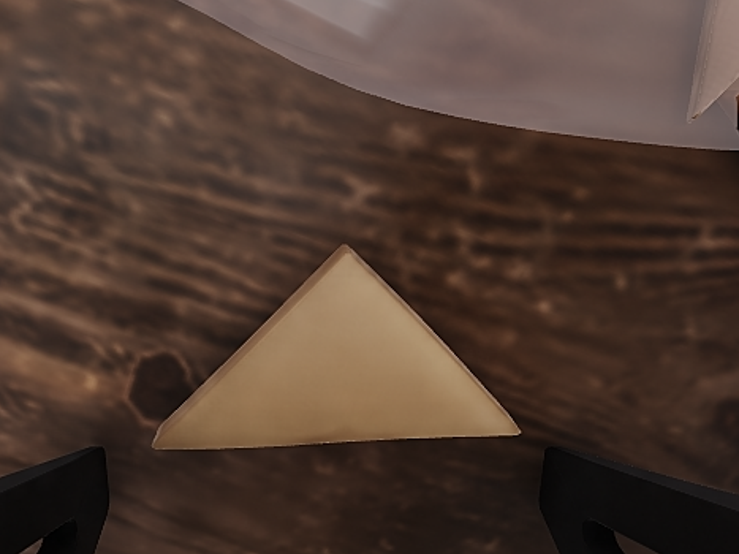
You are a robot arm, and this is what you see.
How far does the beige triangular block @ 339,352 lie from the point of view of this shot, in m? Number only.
0.083
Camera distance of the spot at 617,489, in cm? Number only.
8.5
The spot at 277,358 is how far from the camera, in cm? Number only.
8.1
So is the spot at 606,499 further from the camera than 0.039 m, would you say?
Yes.
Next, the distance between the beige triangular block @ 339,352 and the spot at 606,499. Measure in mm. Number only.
50
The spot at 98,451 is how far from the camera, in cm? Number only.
8.9
